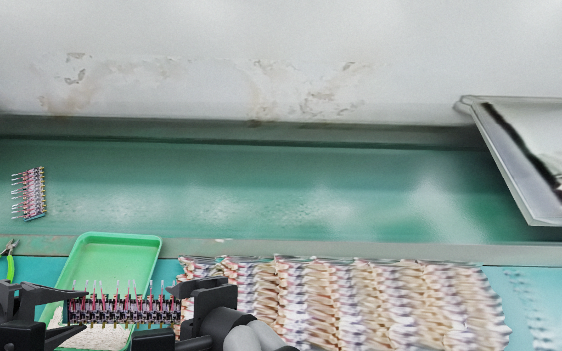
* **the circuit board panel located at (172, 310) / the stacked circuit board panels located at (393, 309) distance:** 36 cm
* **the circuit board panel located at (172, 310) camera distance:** 51 cm
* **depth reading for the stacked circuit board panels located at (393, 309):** 61 cm
